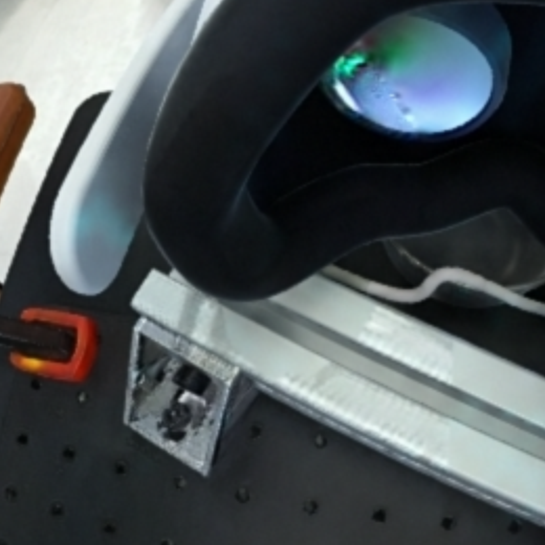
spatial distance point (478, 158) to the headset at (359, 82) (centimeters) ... 4
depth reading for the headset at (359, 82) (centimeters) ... 13
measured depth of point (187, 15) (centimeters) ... 11
